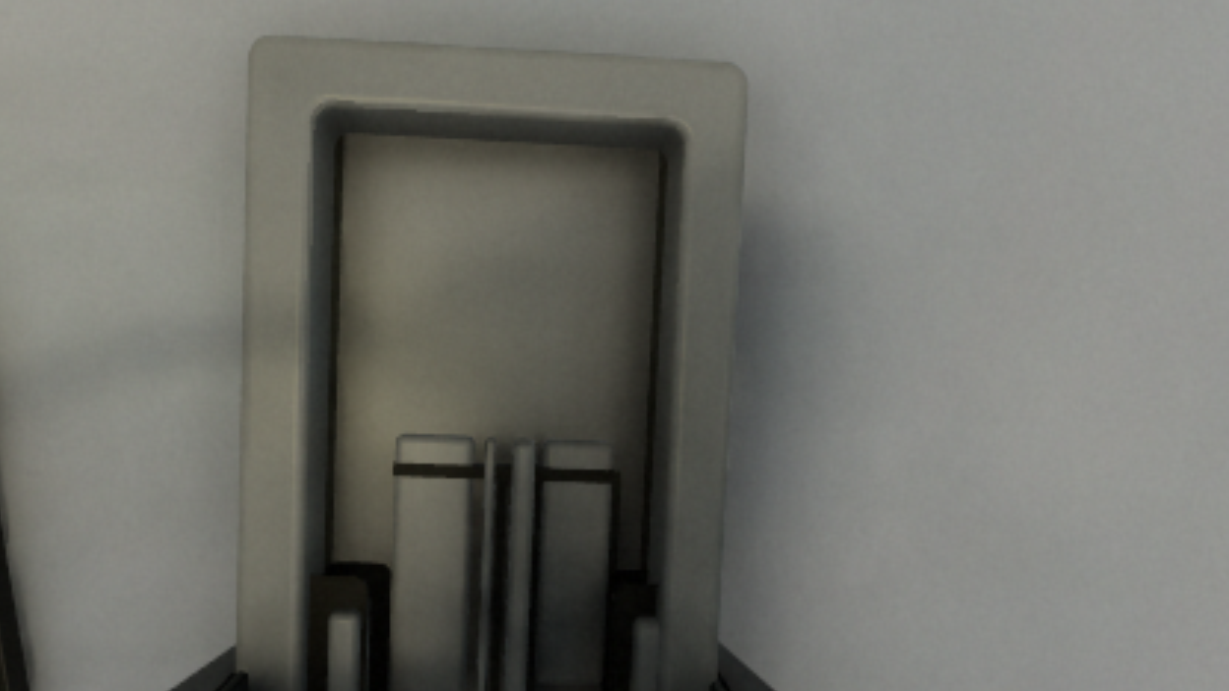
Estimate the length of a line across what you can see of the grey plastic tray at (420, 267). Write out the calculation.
Real span ≈ 5.7 cm
Edge pixels: (236, 640), (717, 650)
Span in pixels = sqrt((717 - 236)^2 + (650 - 640)^2) = 481 px
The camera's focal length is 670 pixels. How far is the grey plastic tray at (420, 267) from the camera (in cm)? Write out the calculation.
Distance = focal length * real span / span in pixels = 670 * 5.7 / 481 = 7.9 cm
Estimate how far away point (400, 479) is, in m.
0.084
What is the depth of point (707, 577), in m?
0.080
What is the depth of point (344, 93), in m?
0.075
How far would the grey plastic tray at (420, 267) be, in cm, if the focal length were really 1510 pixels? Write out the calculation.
Distance = focal length * real span / span in pixels = 1510 * 5.7 / 481 = 17.9 cm
